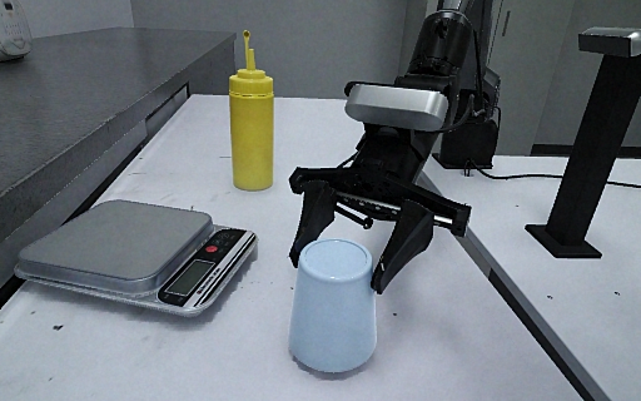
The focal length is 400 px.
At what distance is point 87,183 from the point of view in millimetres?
552

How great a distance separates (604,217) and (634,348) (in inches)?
11.77

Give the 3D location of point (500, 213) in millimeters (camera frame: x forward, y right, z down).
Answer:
(592, 266, 19)

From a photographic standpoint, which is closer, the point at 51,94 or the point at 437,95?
the point at 437,95

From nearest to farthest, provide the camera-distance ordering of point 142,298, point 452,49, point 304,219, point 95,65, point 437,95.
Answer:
point 437,95 < point 304,219 < point 142,298 < point 452,49 < point 95,65

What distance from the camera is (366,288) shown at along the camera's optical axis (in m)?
0.292

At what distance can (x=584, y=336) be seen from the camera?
370 mm

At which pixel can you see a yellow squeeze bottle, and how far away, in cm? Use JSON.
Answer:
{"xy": [257, 174], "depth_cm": 60.1}

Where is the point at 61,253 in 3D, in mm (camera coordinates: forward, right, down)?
(376, -243, 50)

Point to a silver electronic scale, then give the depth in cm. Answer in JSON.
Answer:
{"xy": [105, 256], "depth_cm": 37.6}

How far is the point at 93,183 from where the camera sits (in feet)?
1.873

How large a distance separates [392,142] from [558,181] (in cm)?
52.3

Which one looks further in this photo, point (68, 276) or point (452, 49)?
point (452, 49)

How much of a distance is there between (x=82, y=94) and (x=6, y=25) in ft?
1.537

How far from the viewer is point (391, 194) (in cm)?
34.1

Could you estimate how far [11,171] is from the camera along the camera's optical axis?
40.0 cm

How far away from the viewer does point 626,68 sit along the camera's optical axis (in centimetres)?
41.1

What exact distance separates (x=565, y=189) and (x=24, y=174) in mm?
606

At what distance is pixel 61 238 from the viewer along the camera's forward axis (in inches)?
15.73

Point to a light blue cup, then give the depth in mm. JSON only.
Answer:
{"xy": [331, 338], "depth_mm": 295}
